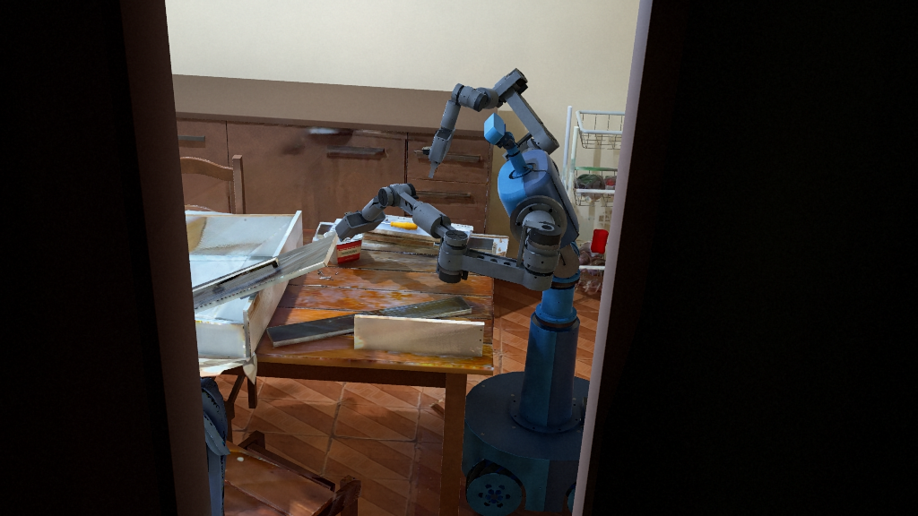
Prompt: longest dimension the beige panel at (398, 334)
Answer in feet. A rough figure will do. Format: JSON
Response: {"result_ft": 1}

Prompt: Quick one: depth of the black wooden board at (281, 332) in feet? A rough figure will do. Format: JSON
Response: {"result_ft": 9}

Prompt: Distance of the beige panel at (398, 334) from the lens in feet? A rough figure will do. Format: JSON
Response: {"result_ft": 8}

